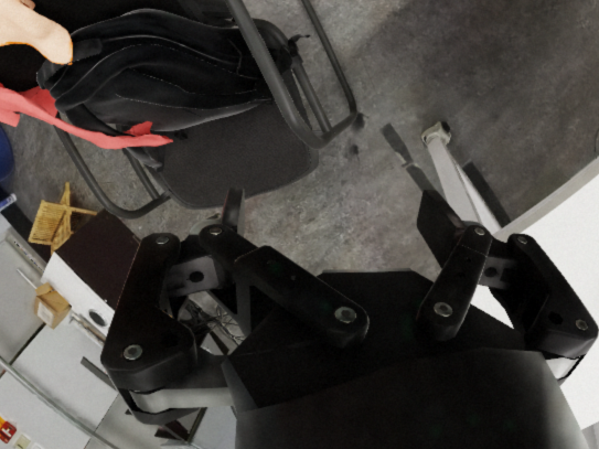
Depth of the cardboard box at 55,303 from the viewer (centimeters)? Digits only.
144.2
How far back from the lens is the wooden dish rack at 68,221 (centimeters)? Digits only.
156.8
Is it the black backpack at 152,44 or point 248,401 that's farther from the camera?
black backpack at 152,44
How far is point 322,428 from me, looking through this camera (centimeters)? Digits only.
4.4
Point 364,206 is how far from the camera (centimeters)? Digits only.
138.4
